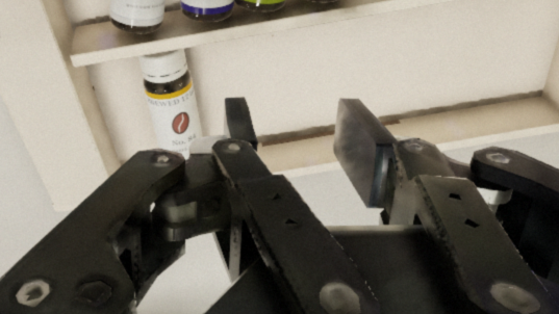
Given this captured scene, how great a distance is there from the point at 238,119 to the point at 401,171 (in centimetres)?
5.0

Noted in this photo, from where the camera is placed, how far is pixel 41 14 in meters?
0.171

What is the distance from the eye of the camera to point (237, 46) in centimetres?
23.0

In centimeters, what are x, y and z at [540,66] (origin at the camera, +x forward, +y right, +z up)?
(27.8, 13.6, 5.2)

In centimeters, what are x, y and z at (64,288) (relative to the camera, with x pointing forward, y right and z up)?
(7.4, -3.5, -2.1)

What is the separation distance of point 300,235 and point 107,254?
34mm

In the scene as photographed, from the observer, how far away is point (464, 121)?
27.9cm

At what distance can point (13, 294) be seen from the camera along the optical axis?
0.237 feet

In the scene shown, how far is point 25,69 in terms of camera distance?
186 mm

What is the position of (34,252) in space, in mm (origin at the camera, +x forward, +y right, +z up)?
(81, -44, -17)

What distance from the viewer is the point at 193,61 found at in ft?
0.754

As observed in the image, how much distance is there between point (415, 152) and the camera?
130 mm

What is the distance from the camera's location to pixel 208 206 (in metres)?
0.125

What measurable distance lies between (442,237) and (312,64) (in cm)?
16.7

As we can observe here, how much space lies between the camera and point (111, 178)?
10.5cm

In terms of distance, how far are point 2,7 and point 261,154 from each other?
5.93 inches

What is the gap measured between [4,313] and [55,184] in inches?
7.03
